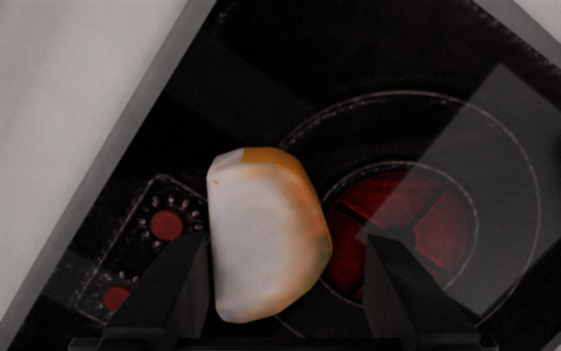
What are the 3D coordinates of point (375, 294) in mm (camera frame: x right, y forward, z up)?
(28, 128, -35)

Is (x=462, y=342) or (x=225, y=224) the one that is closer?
(x=462, y=342)

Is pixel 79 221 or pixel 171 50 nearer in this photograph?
pixel 171 50

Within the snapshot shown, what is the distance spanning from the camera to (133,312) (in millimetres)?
99

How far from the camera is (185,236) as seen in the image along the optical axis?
136mm

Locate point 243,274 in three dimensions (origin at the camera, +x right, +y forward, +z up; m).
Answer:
(-0.012, 0.144, -0.032)

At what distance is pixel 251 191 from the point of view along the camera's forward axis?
0.438 feet

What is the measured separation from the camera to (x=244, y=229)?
0.453 feet

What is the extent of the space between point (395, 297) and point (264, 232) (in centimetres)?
4.6

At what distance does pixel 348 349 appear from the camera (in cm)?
10.4

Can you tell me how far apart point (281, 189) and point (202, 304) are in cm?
4.3

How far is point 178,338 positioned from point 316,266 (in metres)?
0.053

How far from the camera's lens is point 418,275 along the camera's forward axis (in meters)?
0.115

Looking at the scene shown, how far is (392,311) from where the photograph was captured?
0.366 ft

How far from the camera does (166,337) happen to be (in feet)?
0.313

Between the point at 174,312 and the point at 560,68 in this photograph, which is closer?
the point at 174,312

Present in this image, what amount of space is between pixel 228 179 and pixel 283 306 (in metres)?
0.049
